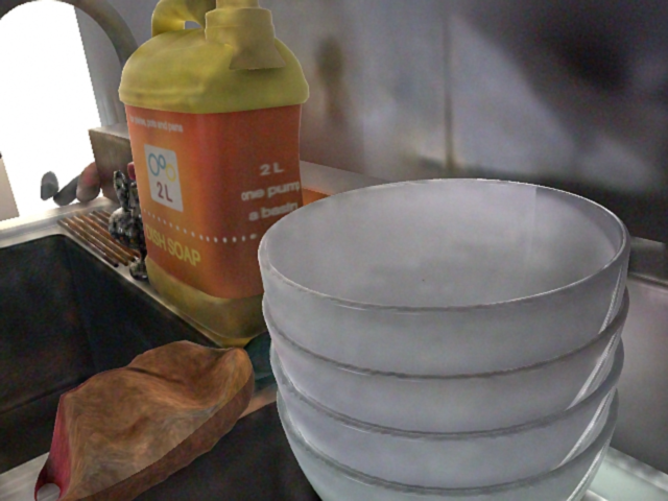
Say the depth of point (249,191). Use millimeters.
383 millimeters.
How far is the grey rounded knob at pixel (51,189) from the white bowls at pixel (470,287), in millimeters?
648 millimeters.
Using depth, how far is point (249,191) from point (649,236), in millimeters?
225 millimeters.
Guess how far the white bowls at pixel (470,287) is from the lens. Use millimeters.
289 millimeters.
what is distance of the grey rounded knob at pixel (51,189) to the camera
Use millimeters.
772 millimeters.
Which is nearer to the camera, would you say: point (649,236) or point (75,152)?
Point (649,236).
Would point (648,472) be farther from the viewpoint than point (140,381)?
Nope.
